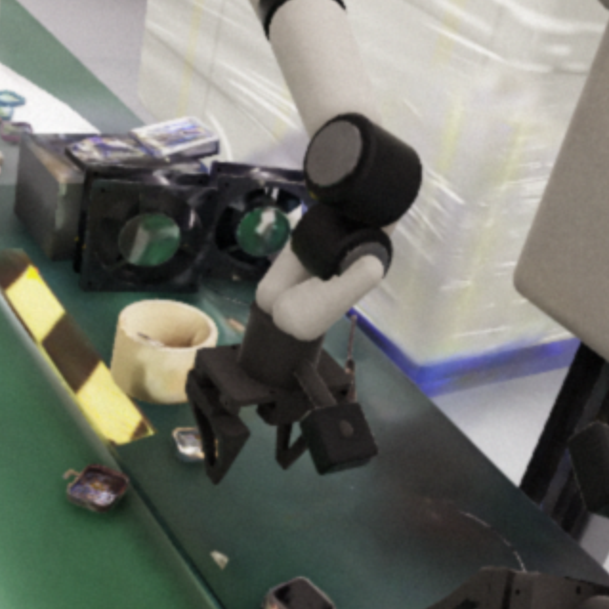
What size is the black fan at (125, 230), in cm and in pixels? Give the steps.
Actual size ≈ 13.0 cm
Endpoints: (78, 226), (209, 237)
Size in the image = √((209 - 78)² + (237 - 226)²) = 131 px
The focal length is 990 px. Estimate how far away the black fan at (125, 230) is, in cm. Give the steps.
Depth = focal length × actual size / size in the image = 990 × 13.0 / 131 = 98.2 cm
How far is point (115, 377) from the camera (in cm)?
89.1
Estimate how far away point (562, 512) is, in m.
1.13
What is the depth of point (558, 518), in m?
1.14
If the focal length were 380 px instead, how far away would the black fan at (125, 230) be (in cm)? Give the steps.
Depth = focal length × actual size / size in the image = 380 × 13.0 / 131 = 37.7 cm
